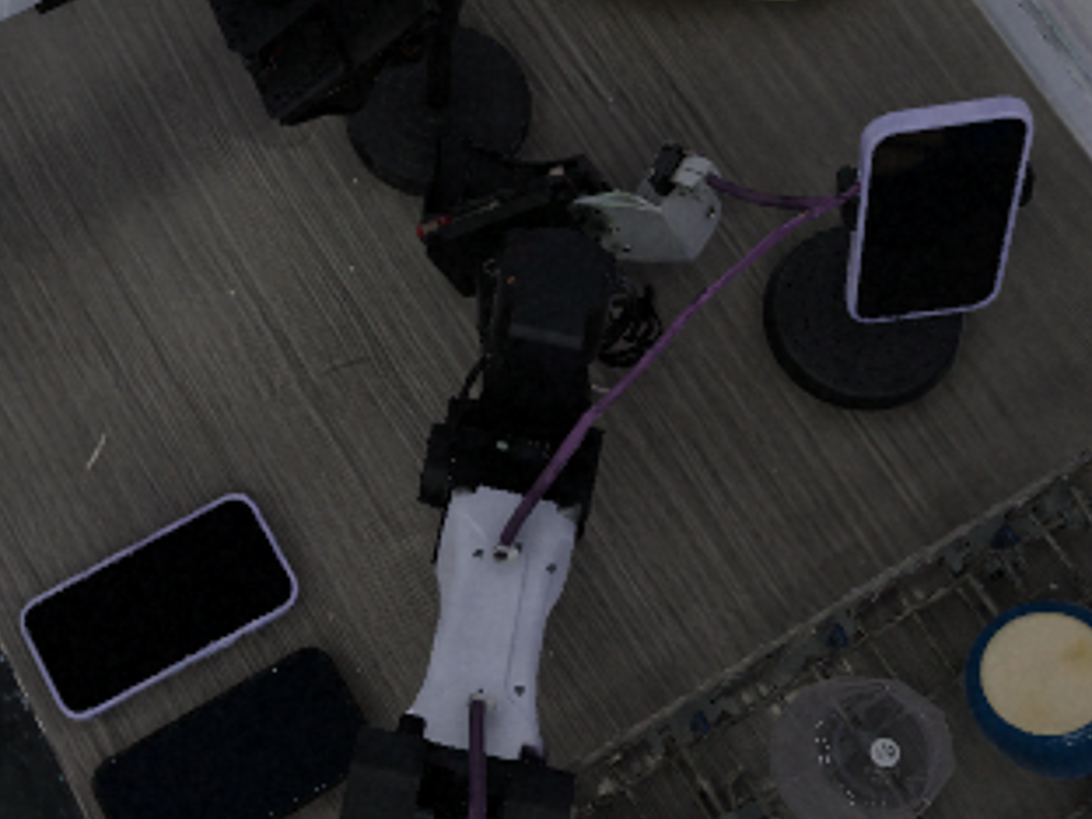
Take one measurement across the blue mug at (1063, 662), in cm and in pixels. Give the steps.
True size ≈ 8.7 cm
Edges: (1056, 599), (1077, 776)
Apparent size = sqrt((1077 - 1056)^2 + (776 - 599)^2) = 178 px
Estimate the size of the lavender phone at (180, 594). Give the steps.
True size ≈ 15.0 cm
Edges: (42, 669), (276, 543)
Apparent size = sqrt((276 - 42)^2 + (669 - 543)^2) = 266 px
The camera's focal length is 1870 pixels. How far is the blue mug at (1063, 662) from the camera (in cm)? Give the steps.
Depth = focal length * true size / apparent size = 1870 * 8.7 / 178 = 91.4 cm
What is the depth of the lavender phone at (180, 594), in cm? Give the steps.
Depth = focal length * true size / apparent size = 1870 * 15.0 / 266 = 105.5 cm
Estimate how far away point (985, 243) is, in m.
0.922
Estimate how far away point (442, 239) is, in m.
1.033
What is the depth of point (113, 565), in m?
1.070
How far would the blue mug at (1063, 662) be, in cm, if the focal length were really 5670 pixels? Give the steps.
Depth = focal length * true size / apparent size = 5670 * 8.7 / 178 = 277.1 cm
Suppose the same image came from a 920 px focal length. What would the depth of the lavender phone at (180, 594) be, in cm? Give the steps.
Depth = focal length * true size / apparent size = 920 * 15.0 / 266 = 51.9 cm
